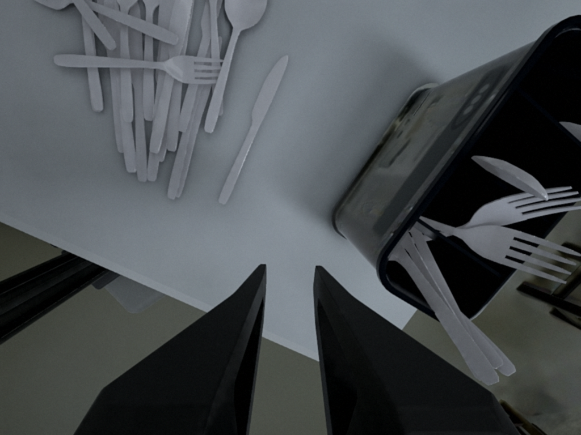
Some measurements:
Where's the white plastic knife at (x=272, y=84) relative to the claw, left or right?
left

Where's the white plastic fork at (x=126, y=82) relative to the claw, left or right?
left

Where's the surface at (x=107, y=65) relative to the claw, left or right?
left

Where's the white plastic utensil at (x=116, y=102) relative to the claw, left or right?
left

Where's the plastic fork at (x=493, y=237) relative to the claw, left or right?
right

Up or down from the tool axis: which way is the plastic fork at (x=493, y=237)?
down

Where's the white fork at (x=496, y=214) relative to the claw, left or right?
right

